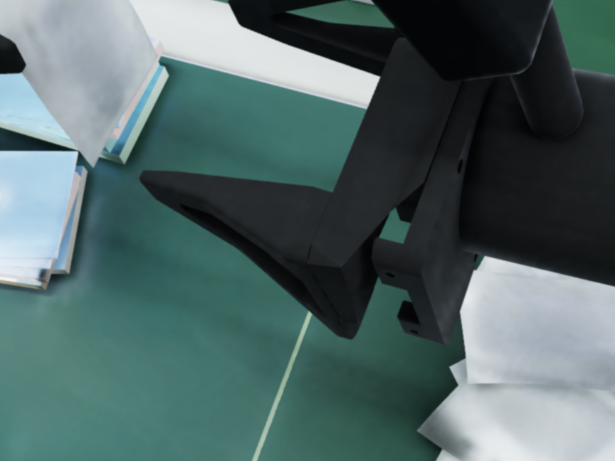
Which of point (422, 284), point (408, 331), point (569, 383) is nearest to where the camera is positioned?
point (422, 284)

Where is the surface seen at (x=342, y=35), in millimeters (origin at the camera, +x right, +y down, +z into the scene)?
(12, -67, 291)

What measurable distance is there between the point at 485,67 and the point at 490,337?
209 millimetres

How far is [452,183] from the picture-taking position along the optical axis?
0.210m

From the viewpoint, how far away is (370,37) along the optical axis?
11.48 inches

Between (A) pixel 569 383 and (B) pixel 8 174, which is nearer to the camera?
(A) pixel 569 383

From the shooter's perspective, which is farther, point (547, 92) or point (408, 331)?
point (408, 331)

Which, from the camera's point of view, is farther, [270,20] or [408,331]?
[270,20]

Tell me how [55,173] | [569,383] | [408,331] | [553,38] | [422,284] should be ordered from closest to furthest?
[553,38]
[422,284]
[408,331]
[569,383]
[55,173]

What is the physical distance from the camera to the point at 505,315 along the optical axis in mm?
361

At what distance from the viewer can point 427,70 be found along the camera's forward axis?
222mm

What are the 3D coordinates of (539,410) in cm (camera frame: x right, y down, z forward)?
(9.6, 7.4, 34.7)

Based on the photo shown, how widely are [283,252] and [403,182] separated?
0.035m

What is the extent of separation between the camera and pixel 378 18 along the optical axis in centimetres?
46.6

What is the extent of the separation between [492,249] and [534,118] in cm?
4.2

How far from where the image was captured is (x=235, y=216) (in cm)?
22.7

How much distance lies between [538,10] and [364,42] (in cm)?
12.8

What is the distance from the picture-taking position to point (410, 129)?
0.716 ft

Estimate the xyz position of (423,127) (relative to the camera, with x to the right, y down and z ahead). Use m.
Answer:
(0.030, -0.027, 0.217)

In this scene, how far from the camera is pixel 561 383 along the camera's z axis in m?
0.346

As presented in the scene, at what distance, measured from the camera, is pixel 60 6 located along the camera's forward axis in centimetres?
27.1

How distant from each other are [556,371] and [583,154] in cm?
16.3

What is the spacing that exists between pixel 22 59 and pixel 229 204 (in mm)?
87
